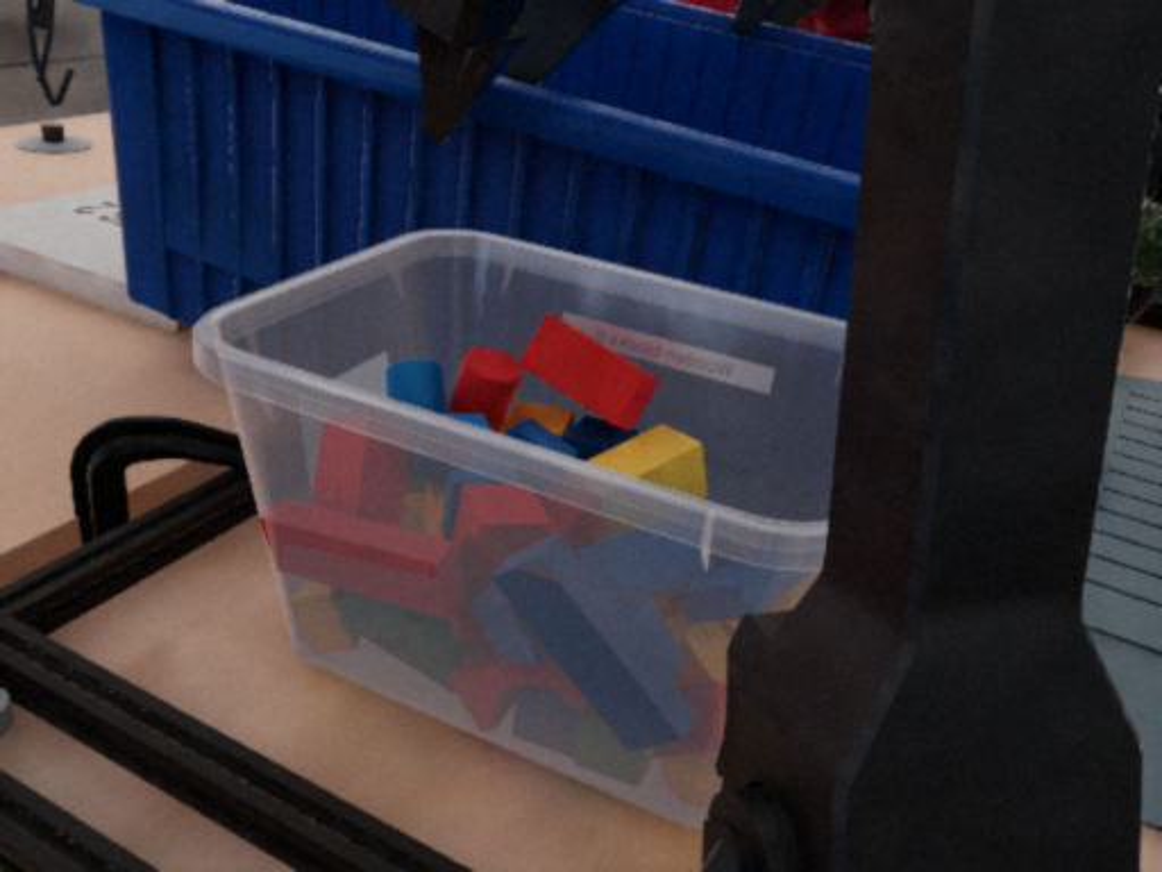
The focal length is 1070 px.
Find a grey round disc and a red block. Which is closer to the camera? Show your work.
Grey round disc: pixel (53, 146), depth ≈ 115.7 cm
Red block: pixel (563, 364), depth ≈ 47.8 cm
Depths: 47.8 < 115.7
Closer: red block
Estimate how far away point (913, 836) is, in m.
0.198
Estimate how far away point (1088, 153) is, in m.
0.182
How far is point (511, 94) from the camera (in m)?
0.494
